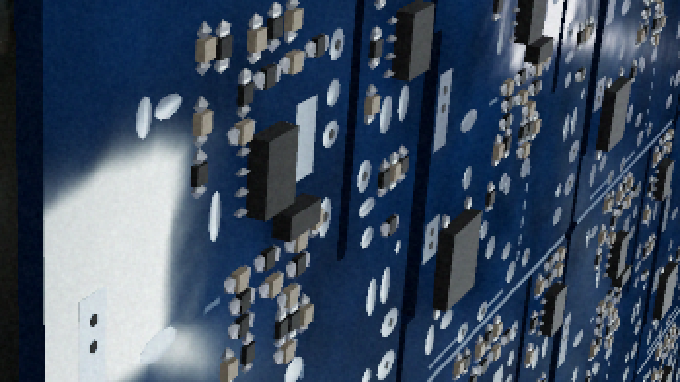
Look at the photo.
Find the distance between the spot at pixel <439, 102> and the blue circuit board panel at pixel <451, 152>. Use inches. Approx. 0.3 inches
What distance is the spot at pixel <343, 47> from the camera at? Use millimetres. Approx. 97 millimetres
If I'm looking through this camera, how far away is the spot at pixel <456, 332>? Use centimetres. Approx. 13.5 centimetres
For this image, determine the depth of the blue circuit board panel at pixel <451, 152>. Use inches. Approx. 4.8 inches
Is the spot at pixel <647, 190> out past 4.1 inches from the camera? Yes
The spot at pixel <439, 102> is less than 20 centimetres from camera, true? Yes
